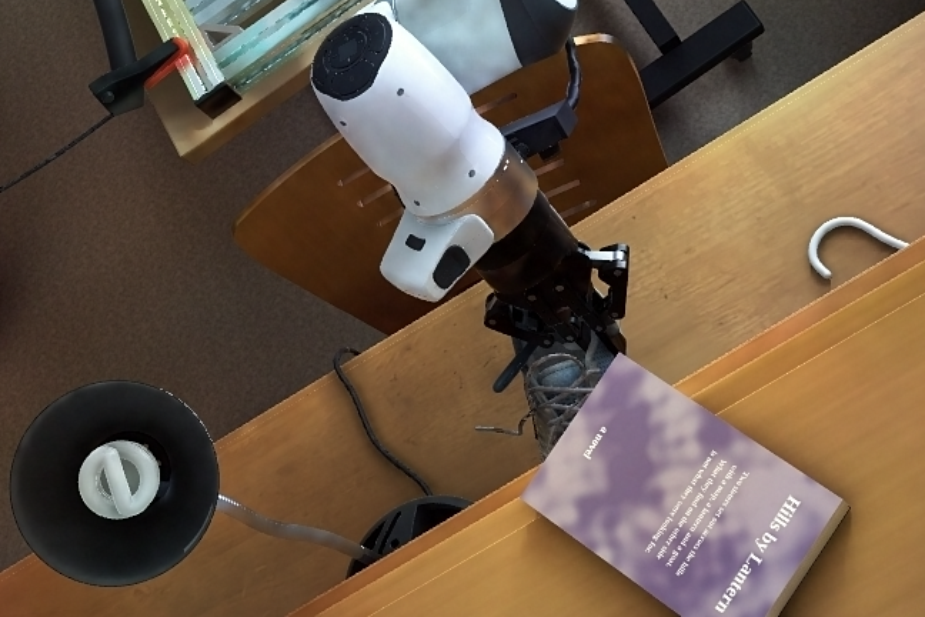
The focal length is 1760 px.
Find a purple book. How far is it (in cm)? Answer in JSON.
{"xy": [733, 539], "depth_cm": 100.8}
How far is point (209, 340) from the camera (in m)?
2.539
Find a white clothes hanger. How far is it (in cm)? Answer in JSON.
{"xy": [830, 224], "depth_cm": 152.1}
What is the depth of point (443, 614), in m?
1.077
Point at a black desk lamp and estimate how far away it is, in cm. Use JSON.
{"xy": [96, 472], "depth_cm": 110.5}
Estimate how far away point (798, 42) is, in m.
2.391
